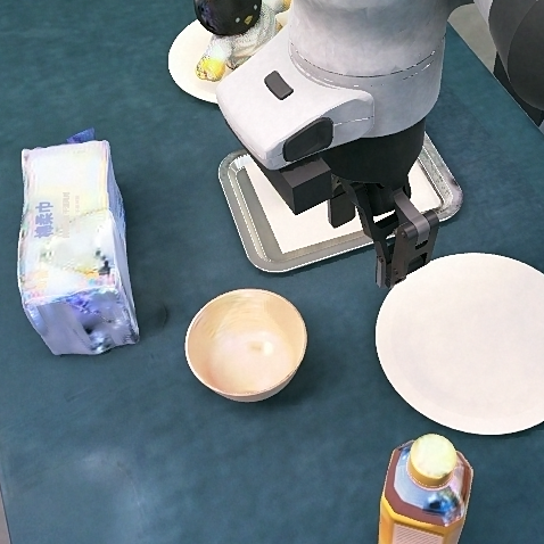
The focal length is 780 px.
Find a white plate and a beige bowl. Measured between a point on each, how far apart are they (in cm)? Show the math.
White plate: pixel (500, 368), depth: about 78.3 cm
Beige bowl: pixel (262, 357), depth: about 81.1 cm
Difference in the image plane: about 24.0 cm
Depth difference = 81.1 - 78.3 = 2.8 cm
Straight-line distance = sqrt(difference in the image plane^2 + depth difference^2) = sqrt(24.0^2 + 2.8^2) = 24.2 cm
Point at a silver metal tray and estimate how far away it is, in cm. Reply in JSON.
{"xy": [239, 188], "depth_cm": 94.9}
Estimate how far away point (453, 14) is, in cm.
224.8
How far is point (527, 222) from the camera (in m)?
0.888
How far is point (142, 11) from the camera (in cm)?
116.3
